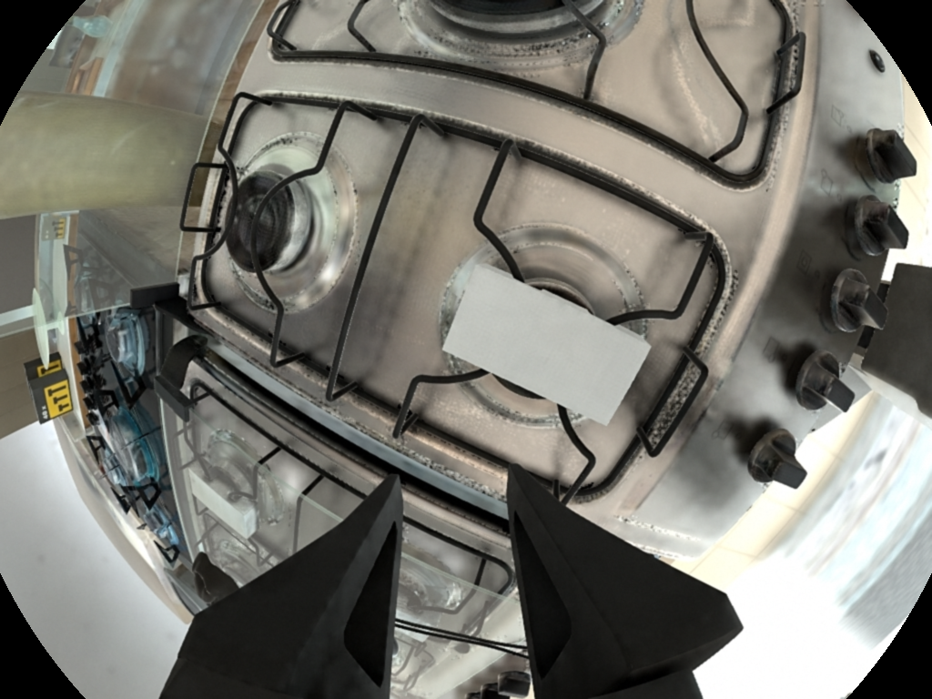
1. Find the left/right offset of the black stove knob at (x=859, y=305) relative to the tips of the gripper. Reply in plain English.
For the black stove knob at (x=859, y=305): 24.2 centimetres to the right.
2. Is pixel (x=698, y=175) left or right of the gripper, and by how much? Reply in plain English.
Something like 14.1 centimetres to the right.
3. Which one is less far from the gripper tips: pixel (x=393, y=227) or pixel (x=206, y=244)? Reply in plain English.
Pixel (x=393, y=227) — that one's closer.
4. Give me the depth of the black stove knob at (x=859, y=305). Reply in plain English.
11.8 centimetres from the camera.
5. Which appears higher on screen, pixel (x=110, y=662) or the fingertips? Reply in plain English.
The fingertips are higher in the frame.
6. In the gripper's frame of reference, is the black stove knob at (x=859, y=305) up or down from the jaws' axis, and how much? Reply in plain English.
Just 5.9 centimetres up.
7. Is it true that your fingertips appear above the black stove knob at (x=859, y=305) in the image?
No.
